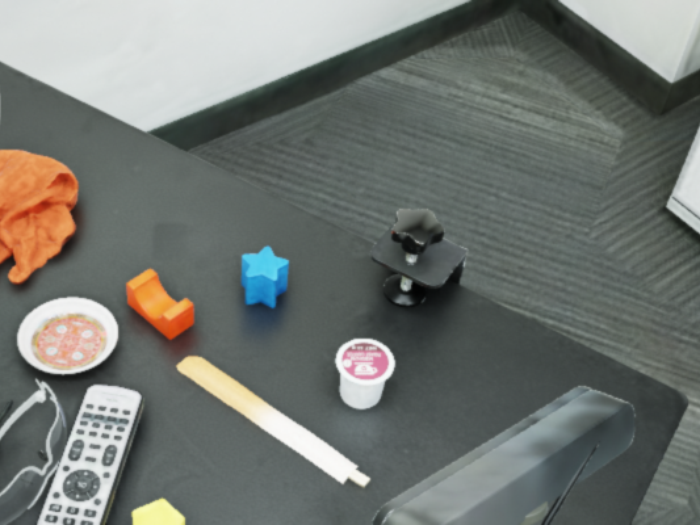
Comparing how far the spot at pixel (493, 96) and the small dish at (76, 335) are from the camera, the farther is the spot at pixel (493, 96).
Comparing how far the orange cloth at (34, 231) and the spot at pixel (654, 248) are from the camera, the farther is the spot at pixel (654, 248).
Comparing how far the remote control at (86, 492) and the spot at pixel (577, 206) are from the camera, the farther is the spot at pixel (577, 206).
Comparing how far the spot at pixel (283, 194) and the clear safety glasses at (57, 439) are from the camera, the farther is the spot at pixel (283, 194).
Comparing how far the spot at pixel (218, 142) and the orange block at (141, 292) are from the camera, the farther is the spot at pixel (218, 142).
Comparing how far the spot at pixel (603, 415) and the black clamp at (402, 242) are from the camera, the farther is the black clamp at (402, 242).
